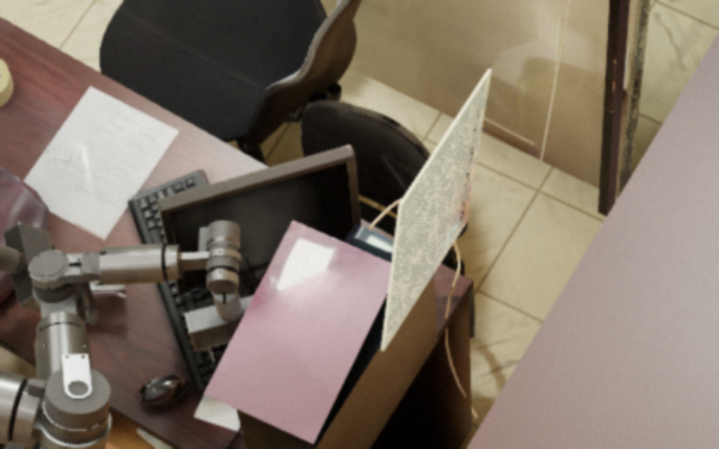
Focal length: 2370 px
- Can you tell how far the black mouse @ column 170, row 385 is from the camera? Use m. Answer in JSON.
- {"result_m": 4.55}
- Can you tell how far the spot at pixel column 287, row 324 is from the camera? Use m. Answer in JSON.
- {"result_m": 4.21}
- Can you tell how far the white form @ column 97, row 146 is from the camera? Use m. Answer in JSON.
- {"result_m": 4.82}
- Can you tell how far the pink rectangular panel @ column 278, row 336 is from the camera? Use m. Answer in JSON.
- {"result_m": 4.20}
- Can you tell how far the spot at pixel column 396, row 181 is from the camera? Use m. Answer in JSON.
- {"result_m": 4.88}
- Can you tell how far the spot at pixel column 24, row 166 is from the camera? Use m. Answer in JSON.
- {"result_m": 4.81}
- Could you estimate how far the spot at pixel column 187, row 411 is from the camera? Use m. Answer in JSON.
- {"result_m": 4.55}
- Quick one: depth of the spot at pixel column 59, row 103? Use m. Answer in JSON.
- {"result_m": 4.87}
